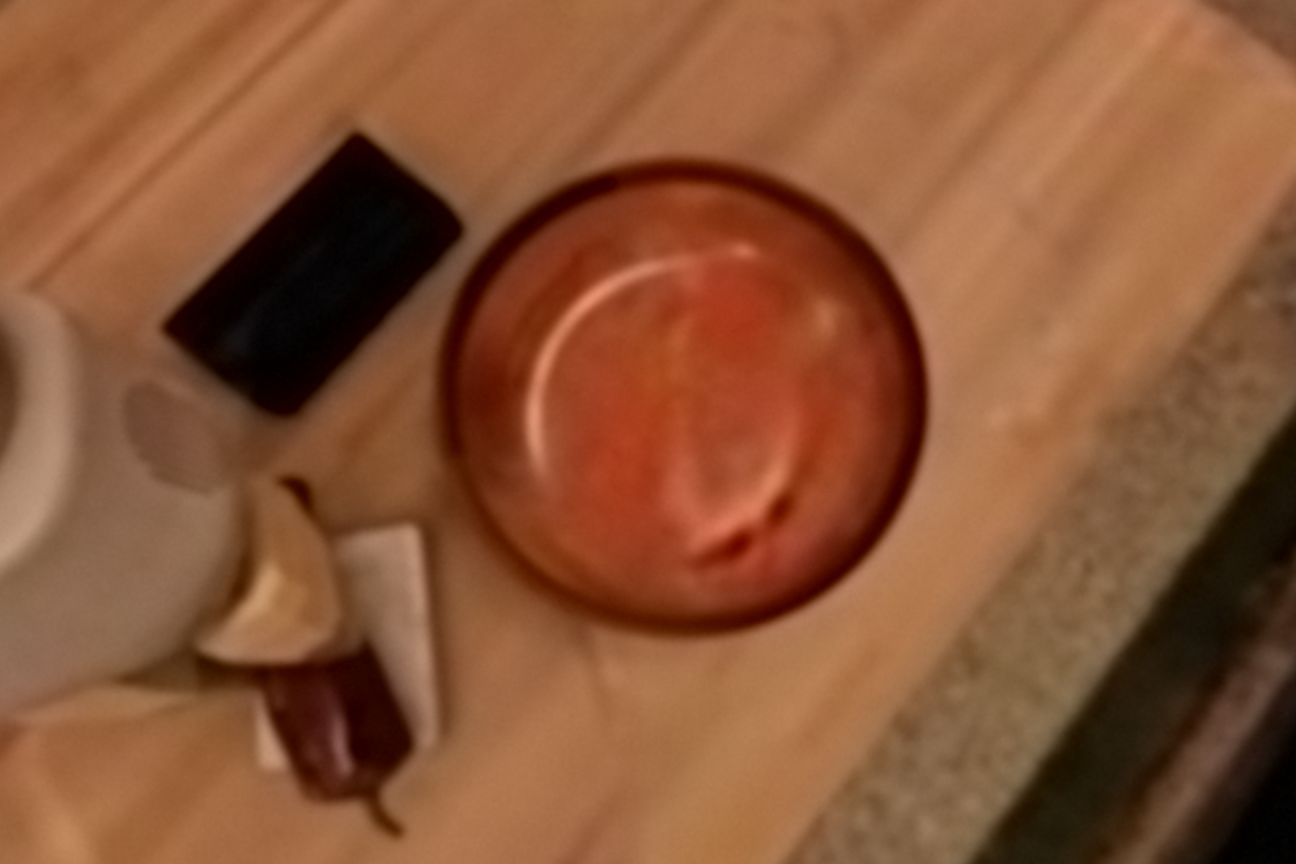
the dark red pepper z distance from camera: 0.230 metres.
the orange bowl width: 0.210 metres.
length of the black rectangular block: 0.129 metres.
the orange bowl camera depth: 0.316 metres.
